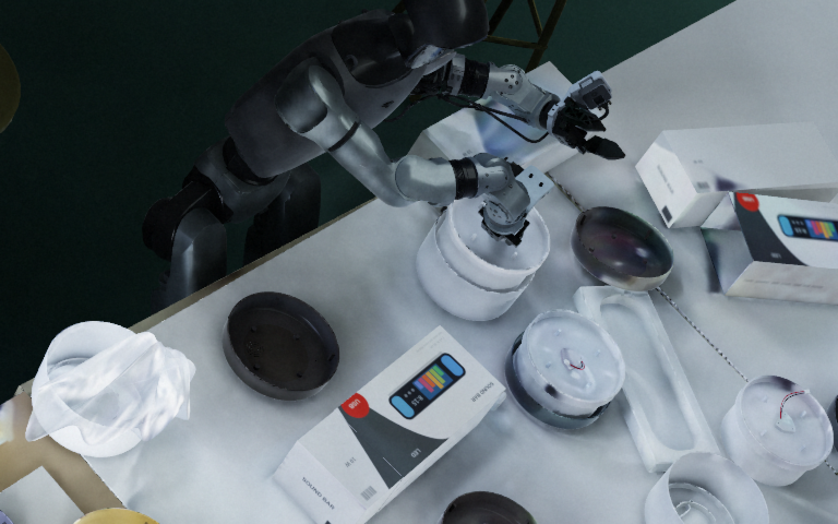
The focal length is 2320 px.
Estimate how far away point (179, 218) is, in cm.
348.9
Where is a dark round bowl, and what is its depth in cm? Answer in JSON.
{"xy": [614, 238], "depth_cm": 382.2}
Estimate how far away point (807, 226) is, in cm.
391.4
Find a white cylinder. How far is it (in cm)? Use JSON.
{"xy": [790, 438], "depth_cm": 363.9}
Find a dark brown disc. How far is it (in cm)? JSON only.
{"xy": [306, 359], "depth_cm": 339.3}
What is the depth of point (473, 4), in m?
3.167
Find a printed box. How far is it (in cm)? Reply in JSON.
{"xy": [804, 240], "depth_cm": 388.8}
